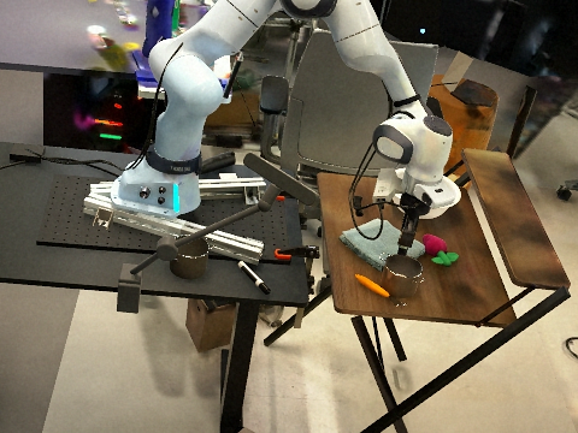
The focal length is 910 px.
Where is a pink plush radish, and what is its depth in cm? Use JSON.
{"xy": [437, 244], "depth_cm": 236.7}
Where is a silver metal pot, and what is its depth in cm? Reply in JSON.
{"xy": [399, 271], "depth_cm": 228.4}
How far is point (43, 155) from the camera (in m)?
2.503
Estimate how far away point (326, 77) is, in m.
2.992
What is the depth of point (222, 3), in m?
2.037
